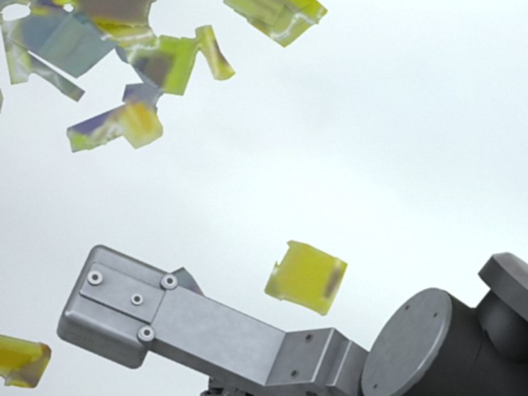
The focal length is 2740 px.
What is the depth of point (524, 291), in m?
1.183
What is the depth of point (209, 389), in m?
1.433
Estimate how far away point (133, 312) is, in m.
1.252
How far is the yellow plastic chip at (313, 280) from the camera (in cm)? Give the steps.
Real size ≈ 3.9 cm
Opposite edges: (274, 264), (338, 290)
Apparent size = √((338 − 274)² + (290 − 264)²) = 69 px
Distance from the camera = focal length × real size / apparent size = 2740 × 3.9 / 69 = 154.9 cm
